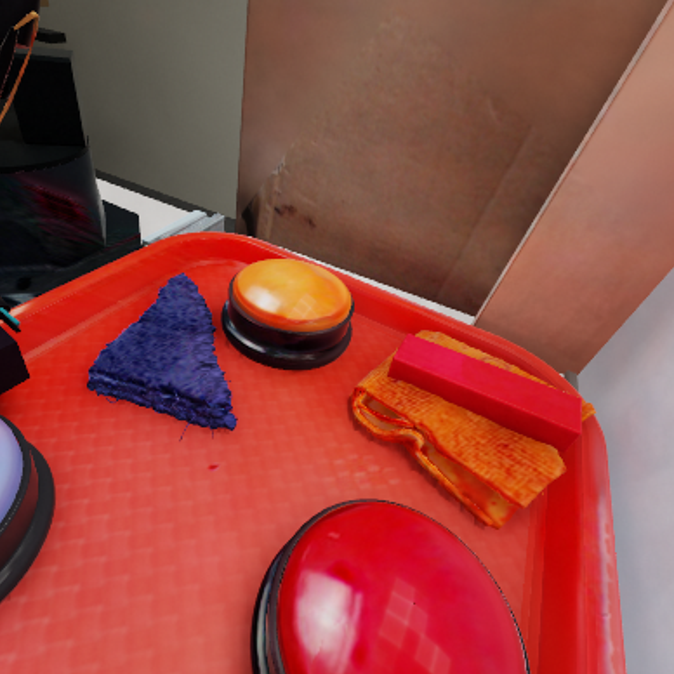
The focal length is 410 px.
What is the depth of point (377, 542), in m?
0.123
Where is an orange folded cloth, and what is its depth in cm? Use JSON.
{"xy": [455, 443], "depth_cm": 18.0}
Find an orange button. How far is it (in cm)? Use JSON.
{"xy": [297, 318], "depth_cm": 21.4}
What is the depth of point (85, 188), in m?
0.264
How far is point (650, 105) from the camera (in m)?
0.185
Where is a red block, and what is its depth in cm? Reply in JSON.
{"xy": [555, 417], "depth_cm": 17.7}
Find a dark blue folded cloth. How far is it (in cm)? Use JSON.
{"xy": [157, 370], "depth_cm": 19.5}
